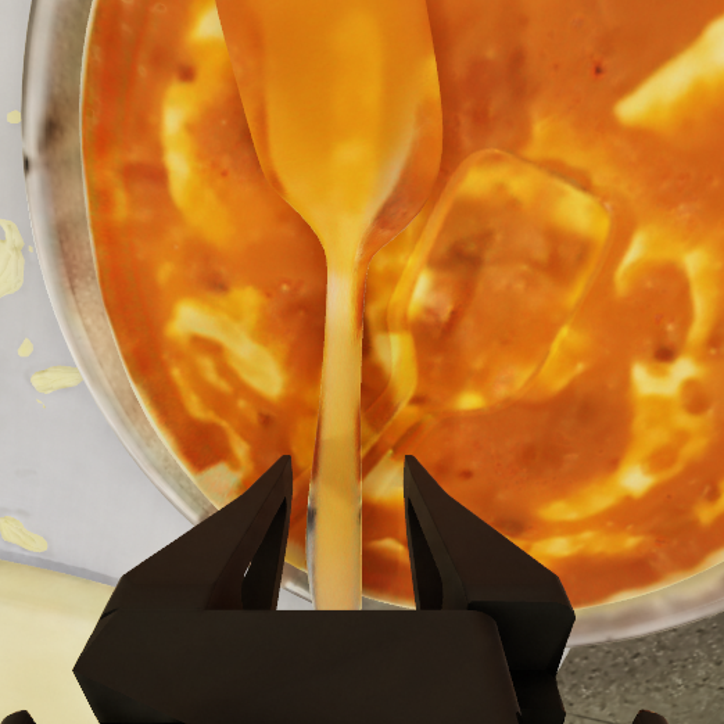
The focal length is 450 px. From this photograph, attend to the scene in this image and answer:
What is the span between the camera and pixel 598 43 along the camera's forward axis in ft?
0.48

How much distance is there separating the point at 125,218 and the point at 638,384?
0.21m

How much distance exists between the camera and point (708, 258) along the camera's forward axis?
0.17 meters

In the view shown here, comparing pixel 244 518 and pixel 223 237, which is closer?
pixel 244 518

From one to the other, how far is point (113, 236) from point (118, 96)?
45mm

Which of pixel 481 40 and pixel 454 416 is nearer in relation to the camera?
pixel 481 40

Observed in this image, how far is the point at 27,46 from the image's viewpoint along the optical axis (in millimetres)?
130

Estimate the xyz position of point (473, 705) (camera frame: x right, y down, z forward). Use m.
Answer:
(0.016, 0.050, 0.067)

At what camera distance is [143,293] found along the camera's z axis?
17.0 cm

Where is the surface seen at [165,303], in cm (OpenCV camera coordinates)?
(-7.5, -2.3, 17.2)

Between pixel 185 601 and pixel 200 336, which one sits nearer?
pixel 185 601

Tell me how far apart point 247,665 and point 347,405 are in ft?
0.33

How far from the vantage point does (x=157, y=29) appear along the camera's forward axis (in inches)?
5.60

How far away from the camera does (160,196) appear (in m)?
0.16

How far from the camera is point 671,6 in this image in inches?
5.69

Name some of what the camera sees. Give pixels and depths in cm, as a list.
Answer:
- orange spatula (352, 136): 14.6 cm

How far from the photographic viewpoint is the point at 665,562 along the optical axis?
201mm

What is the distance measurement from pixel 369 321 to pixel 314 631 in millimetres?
117
